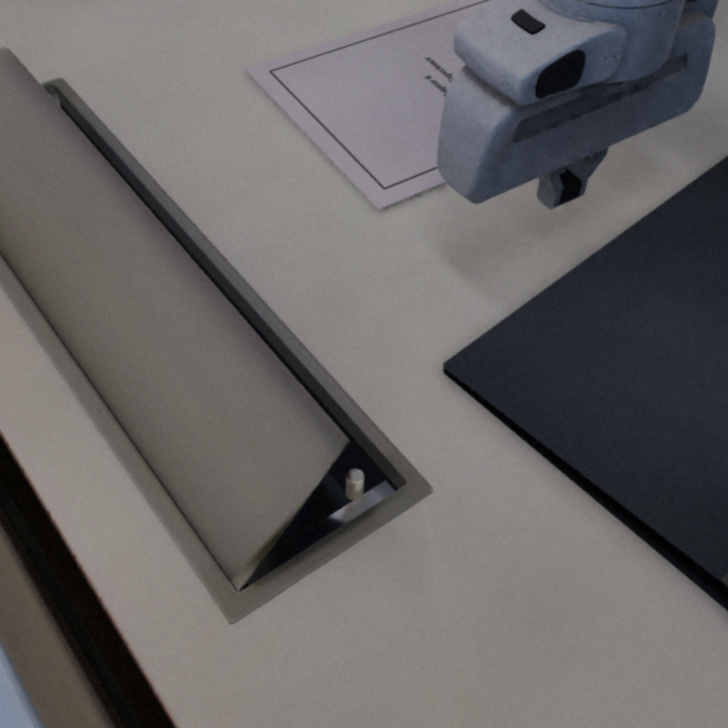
Operator: Tell me the distance from the camera to point (306, 301).
Robot: Roughly 24.6 inches
Operator: Depth reading at point (233, 685)?
Robot: Roughly 18.1 inches
Operator: Estimate depth: point (67, 188).
Robot: Roughly 24.8 inches
Operator: what depth is point (28, 399) at
Robot: Roughly 22.3 inches
Operator: How do point (407, 713) and point (254, 315) compare, which is closer to the camera?
Robot: Point (407, 713)
Operator: Tell me how far into the scene point (374, 634) sits, measured from the camera.
Robot: Roughly 18.9 inches
Operator: How far do you reckon point (67, 188) is from point (374, 634)?
Robot: Roughly 14.6 inches
